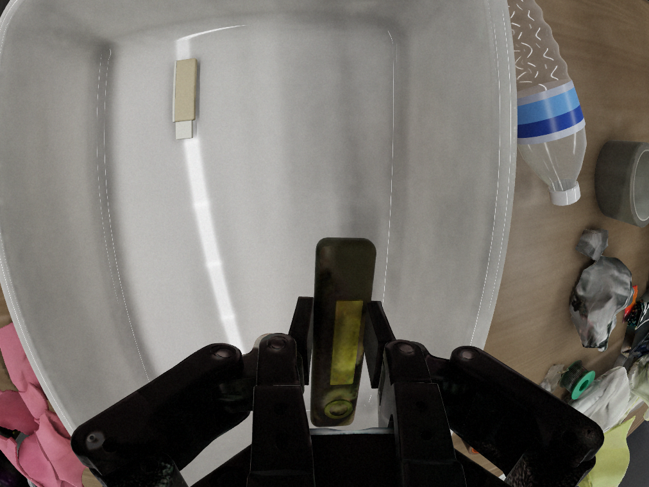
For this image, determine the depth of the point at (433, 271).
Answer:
It's 6.5 inches away.
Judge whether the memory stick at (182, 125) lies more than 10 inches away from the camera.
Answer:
No.
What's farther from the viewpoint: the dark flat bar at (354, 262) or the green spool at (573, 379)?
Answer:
My answer is the green spool.
